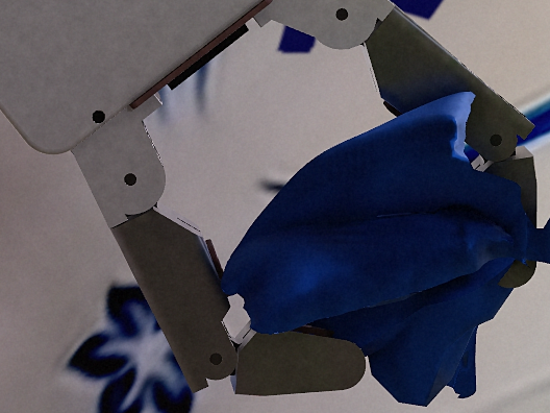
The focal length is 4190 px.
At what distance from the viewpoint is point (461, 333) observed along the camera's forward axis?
5.602ft

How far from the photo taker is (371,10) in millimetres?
1675

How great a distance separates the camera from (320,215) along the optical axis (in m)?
1.662

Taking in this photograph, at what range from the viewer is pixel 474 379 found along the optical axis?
1.743 m

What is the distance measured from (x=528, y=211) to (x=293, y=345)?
0.110 metres

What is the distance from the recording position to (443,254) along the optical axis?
1.663m

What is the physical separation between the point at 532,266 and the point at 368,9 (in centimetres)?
12.5

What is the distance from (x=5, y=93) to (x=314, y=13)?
127mm

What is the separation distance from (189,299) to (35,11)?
0.132 meters

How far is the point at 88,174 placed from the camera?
5.502 feet

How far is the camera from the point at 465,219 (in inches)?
65.78

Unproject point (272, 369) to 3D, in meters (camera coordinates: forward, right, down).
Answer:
(1.695, -0.001, 0.066)

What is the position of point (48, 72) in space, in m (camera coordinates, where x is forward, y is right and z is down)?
(1.668, -0.090, -0.053)

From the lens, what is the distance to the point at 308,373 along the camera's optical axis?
1.696 meters
